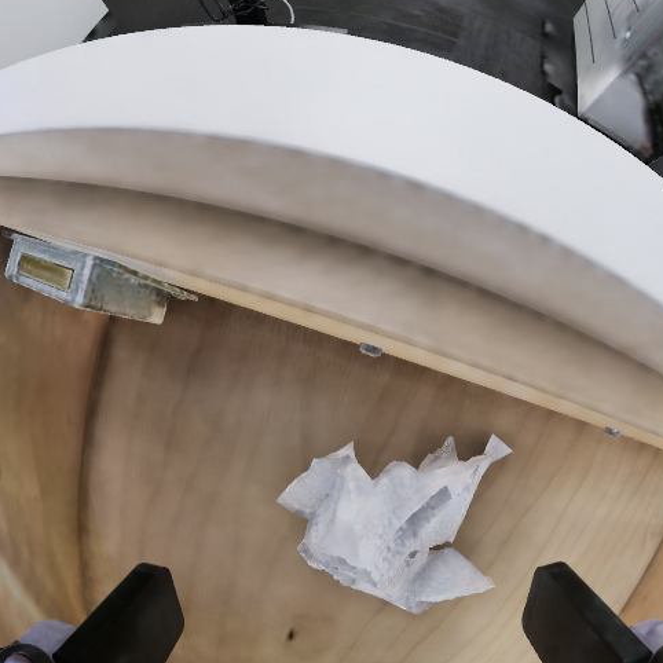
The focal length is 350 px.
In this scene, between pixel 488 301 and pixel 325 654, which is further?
pixel 325 654

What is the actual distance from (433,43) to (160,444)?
1320mm

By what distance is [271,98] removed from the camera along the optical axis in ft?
0.10

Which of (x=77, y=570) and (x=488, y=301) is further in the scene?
(x=77, y=570)

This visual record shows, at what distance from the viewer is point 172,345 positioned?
0.14 meters

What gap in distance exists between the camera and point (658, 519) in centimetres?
11.9

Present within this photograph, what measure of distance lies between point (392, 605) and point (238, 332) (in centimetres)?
14.5

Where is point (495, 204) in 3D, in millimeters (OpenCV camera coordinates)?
(15, -12, 29)

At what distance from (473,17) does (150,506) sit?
1.59 m

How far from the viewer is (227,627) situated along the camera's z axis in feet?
0.43

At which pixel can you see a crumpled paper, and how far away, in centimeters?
(348,530), 7.2 centimeters

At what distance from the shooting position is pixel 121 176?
50 millimetres

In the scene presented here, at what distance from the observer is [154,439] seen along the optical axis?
13.7 centimetres

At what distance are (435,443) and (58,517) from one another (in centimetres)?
18.5

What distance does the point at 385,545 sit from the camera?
7.8 cm

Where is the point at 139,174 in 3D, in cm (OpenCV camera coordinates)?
(-3.1, -2.6, 4.7)

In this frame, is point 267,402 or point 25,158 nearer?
point 25,158

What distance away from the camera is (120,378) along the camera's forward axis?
140 millimetres
